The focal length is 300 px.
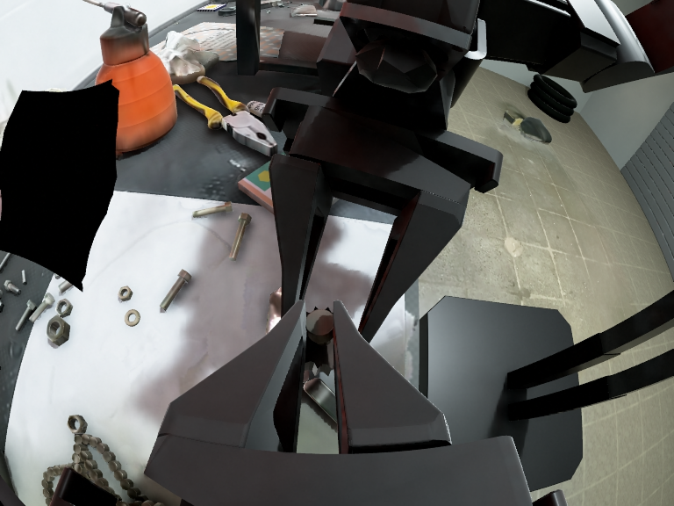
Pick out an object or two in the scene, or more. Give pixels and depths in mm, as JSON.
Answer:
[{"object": "yellow handled pliers", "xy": [237, 122], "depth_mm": 263}, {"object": "nut", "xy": [59, 321], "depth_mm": 144}]

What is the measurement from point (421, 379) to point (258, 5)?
86.4cm

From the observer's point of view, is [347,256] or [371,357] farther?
[347,256]

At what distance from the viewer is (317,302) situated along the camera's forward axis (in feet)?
0.637

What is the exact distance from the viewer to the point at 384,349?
183 mm

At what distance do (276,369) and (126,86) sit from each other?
274mm

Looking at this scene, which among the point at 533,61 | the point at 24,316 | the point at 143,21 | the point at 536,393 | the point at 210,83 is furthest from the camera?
the point at 536,393

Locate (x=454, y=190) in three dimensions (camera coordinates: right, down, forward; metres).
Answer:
(0.044, -0.023, 0.106)

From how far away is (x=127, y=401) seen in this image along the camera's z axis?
0.456 ft

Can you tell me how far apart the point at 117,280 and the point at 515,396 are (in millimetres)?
944

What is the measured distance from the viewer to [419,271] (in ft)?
0.373

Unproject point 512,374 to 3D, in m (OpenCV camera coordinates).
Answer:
(0.498, 0.346, 0.720)

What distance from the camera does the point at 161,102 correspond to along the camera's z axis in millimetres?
232

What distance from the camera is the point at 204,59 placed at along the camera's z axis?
12.76 inches

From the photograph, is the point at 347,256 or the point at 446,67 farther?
the point at 347,256

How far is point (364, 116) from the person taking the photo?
109mm

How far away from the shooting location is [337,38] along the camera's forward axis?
11.4 cm

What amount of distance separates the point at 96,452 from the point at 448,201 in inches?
9.21
